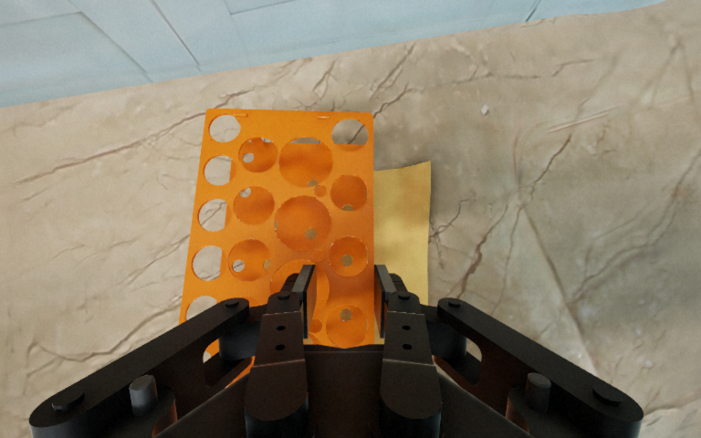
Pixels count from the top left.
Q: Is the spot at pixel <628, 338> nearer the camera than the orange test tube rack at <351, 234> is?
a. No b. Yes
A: a.
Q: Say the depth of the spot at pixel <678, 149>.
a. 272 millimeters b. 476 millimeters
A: a.
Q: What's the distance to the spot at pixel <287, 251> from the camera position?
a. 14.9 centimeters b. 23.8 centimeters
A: a.
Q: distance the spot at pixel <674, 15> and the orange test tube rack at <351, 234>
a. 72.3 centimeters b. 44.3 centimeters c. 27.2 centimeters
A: b.
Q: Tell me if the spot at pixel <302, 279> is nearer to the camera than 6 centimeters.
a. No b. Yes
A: a.
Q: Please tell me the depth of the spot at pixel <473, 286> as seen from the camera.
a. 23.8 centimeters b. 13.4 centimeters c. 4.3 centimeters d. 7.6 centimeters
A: a.
